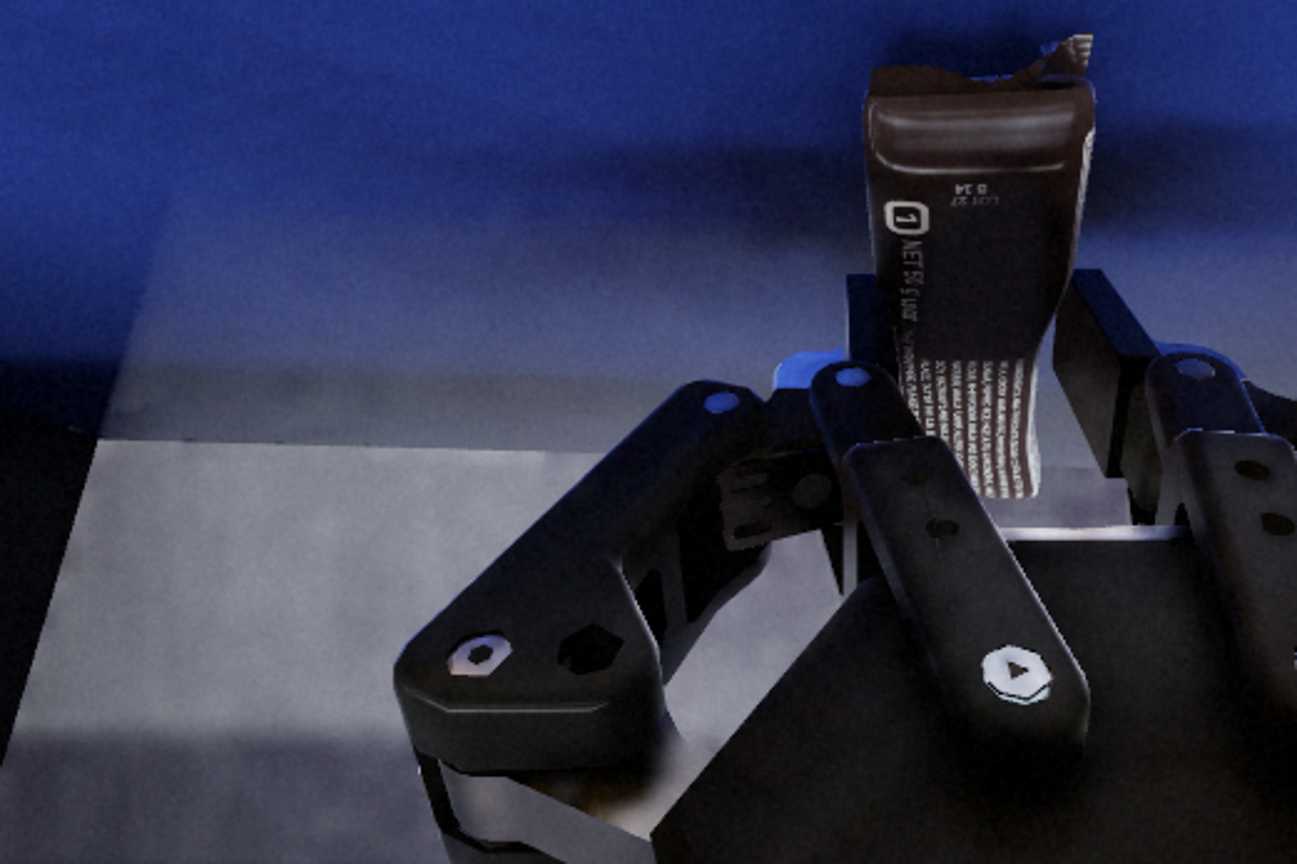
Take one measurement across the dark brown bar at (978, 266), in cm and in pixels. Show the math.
True size ≈ 3.2 cm
Opposite edges: (873, 266), (1072, 266)
Size in the image = 1072 - 873 = 199 px
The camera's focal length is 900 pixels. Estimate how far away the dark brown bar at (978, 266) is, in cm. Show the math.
Distance = focal length · true size / size in the image = 900 · 3.2 / 199 = 14.5 cm
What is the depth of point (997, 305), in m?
0.153
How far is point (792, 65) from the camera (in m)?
0.146
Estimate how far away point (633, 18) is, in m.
0.136
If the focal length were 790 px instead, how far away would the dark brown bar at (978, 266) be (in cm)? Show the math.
Distance = focal length · true size / size in the image = 790 · 3.2 / 199 = 12.7 cm
